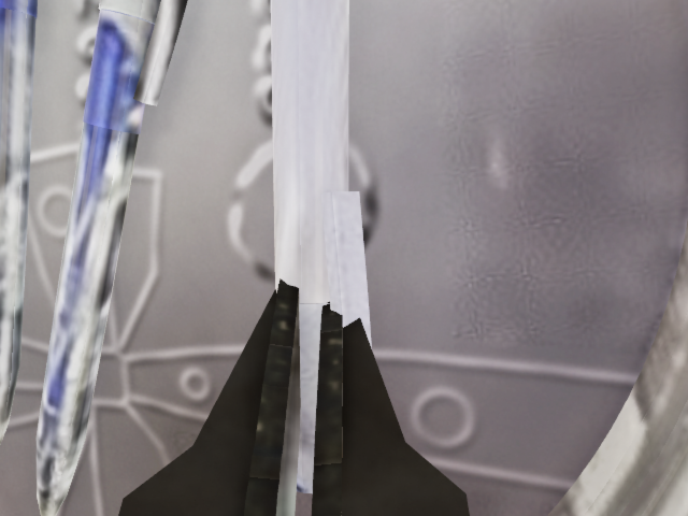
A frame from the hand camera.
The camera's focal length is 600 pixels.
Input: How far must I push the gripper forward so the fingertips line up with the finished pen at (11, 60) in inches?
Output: Looks like 1.9 in.
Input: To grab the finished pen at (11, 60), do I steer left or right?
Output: From what I can see, left.
